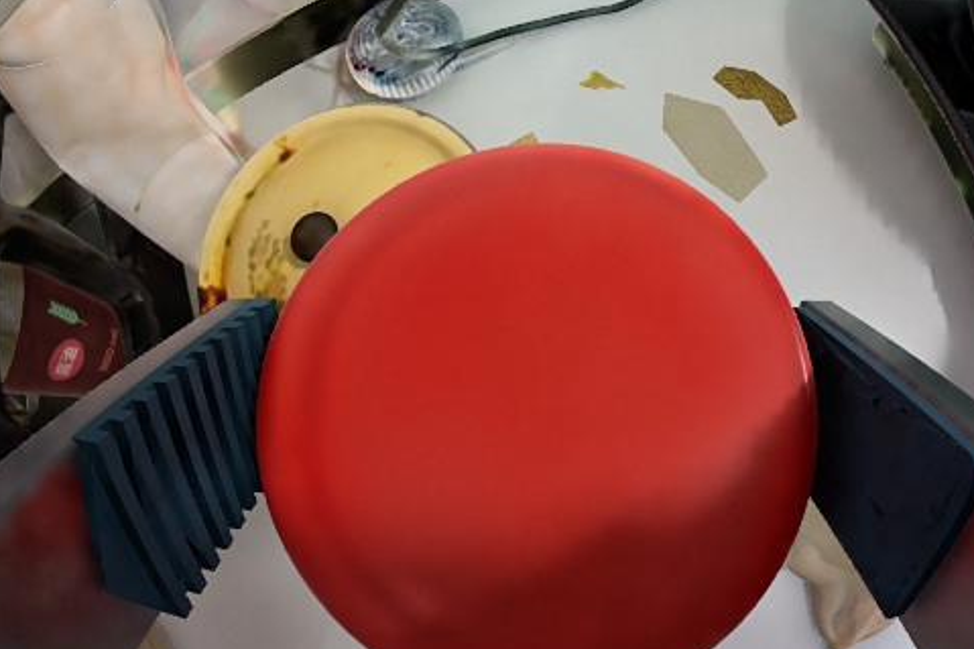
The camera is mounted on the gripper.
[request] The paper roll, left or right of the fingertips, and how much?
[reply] Left 21.5cm
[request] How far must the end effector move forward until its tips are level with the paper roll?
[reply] Approx. 14.9cm
